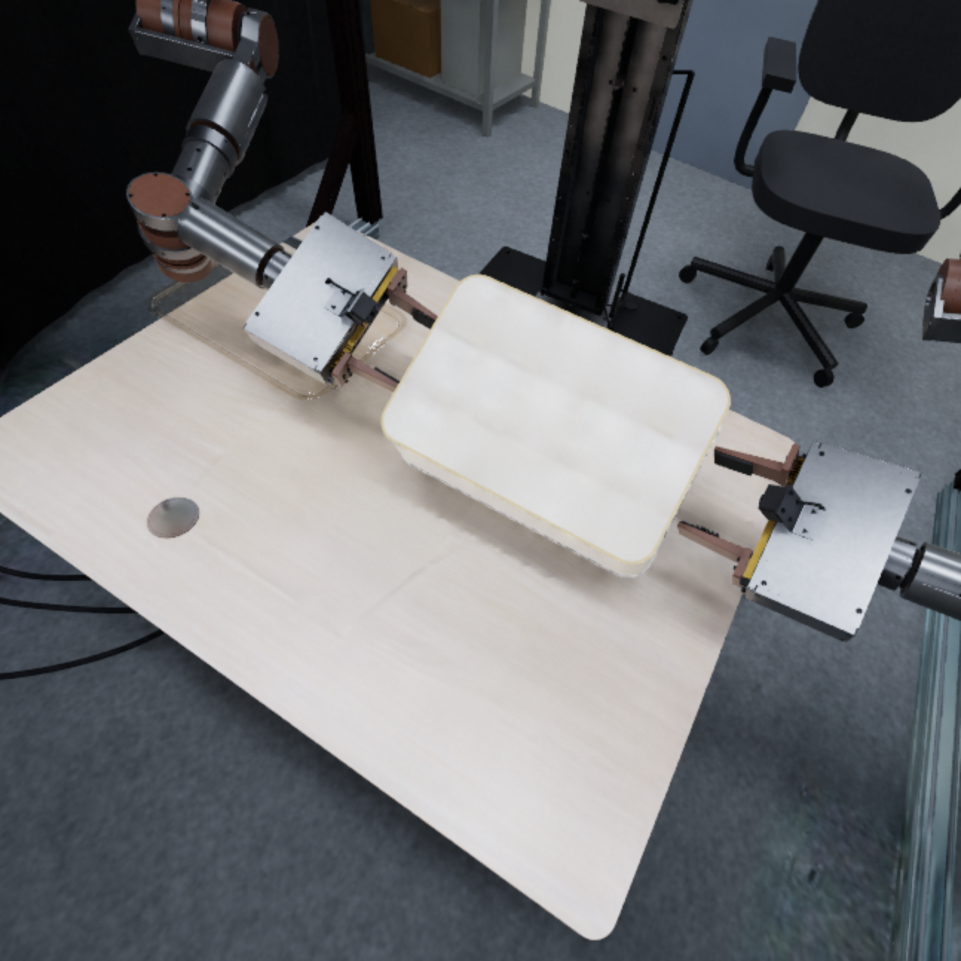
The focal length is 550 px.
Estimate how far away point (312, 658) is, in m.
0.52
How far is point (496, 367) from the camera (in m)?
0.52
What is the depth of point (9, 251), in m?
1.34
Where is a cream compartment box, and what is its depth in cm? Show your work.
Position in the image: (523, 363)
Edge pixels: (418, 348), (689, 488)
Size in pixels = √((689 - 418)² + (488 - 348)²) = 305 px
Real size ≈ 28.3 cm
Depth = focal length · real size / size in pixels = 550 · 28.3 / 305 = 51.0 cm
